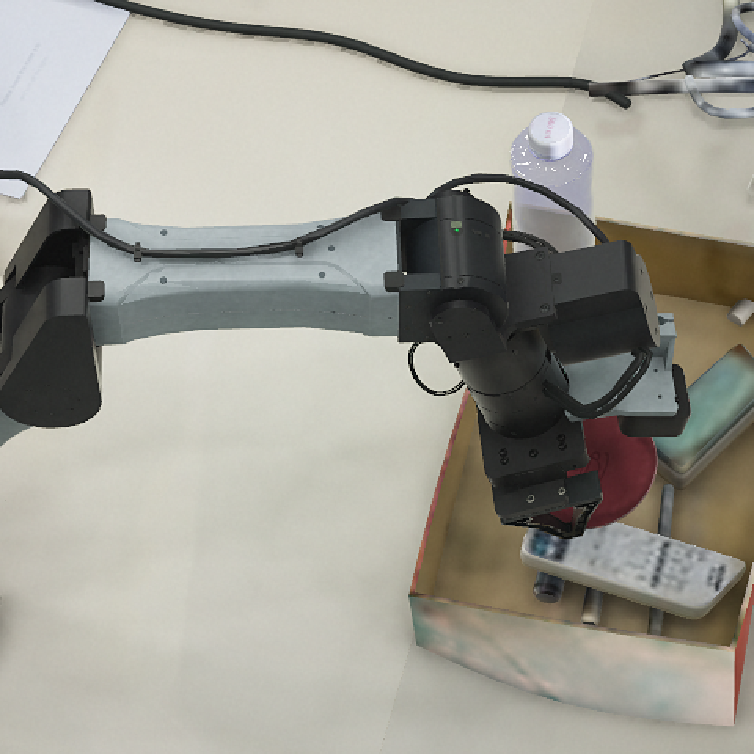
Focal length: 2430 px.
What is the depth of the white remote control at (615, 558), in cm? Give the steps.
True span ≈ 14.2 cm
Edges: (526, 531), (727, 593)
Span in the image = sqrt((727 - 526)^2 + (593 - 531)^2) = 210 px
Depth = focal length * true span / span in the image = 2430 * 14.2 / 210 = 164.3 cm
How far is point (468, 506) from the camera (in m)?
1.76
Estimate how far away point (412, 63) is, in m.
1.98
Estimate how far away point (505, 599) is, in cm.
171.4
